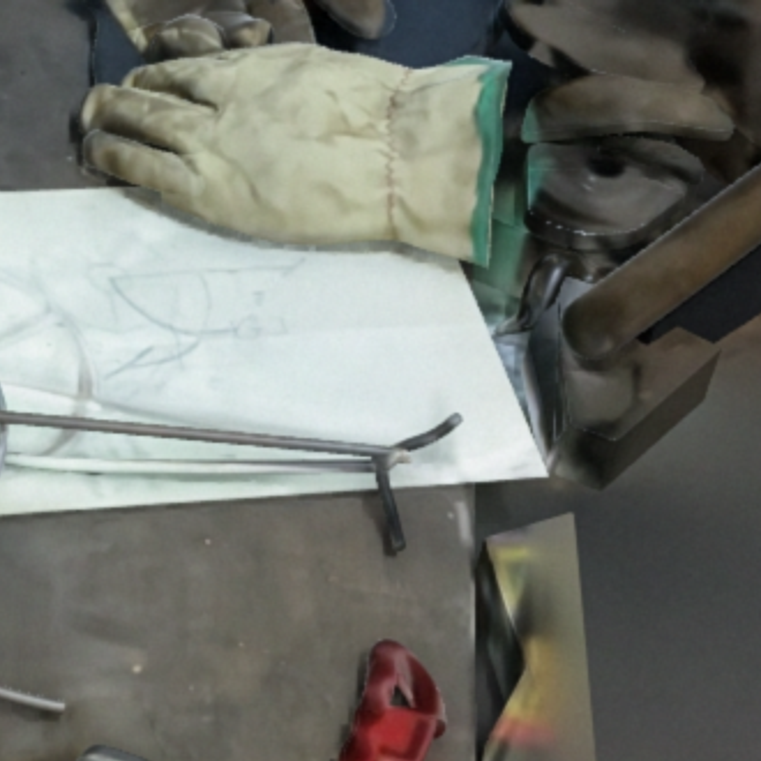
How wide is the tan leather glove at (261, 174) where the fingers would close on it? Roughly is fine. approximately 0.1 meters
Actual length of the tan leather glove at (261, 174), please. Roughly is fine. approximately 0.2 meters
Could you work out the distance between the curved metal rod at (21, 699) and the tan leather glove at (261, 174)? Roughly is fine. approximately 0.4 meters
